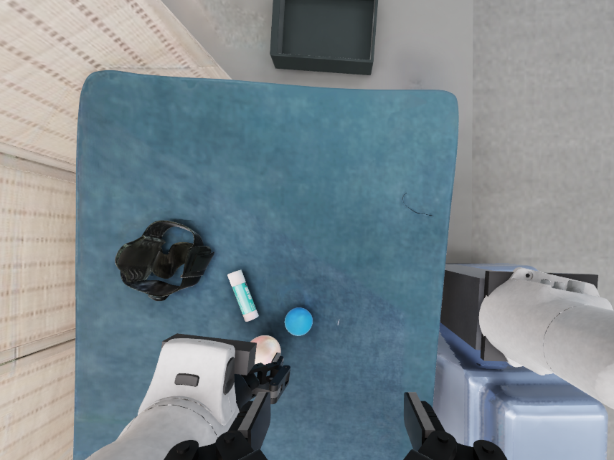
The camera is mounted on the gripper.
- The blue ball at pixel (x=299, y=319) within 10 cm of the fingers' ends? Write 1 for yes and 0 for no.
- 0
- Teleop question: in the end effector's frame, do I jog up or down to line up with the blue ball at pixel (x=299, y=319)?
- down
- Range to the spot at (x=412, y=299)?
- 51.2 cm
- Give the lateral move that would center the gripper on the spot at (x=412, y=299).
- right: 14.0 cm
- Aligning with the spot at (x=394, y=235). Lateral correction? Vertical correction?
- right: 10.6 cm, then up: 11.7 cm
